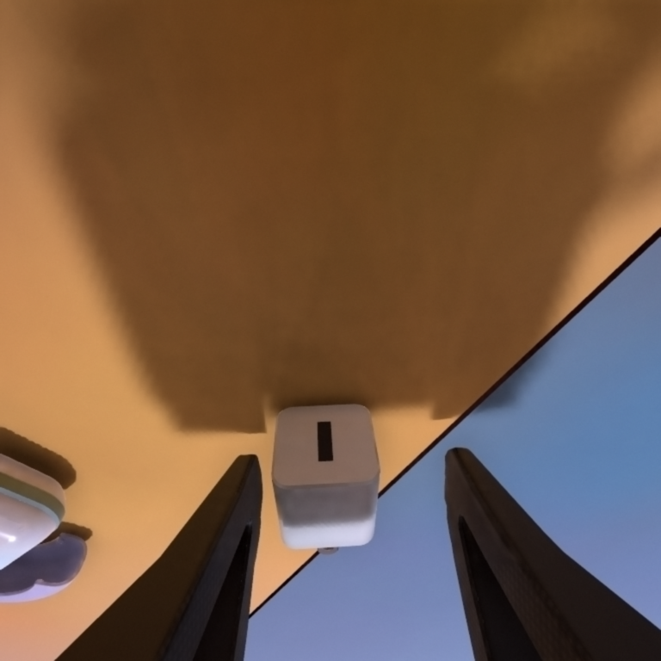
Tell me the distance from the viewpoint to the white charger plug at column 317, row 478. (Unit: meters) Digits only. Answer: 0.086
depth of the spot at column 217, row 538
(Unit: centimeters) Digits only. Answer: 6.8
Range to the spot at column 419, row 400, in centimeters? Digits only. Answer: 10.8
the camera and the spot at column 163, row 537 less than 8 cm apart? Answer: No
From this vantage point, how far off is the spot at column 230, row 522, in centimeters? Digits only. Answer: 7.3
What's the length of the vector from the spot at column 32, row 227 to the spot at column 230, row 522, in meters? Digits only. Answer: 0.070
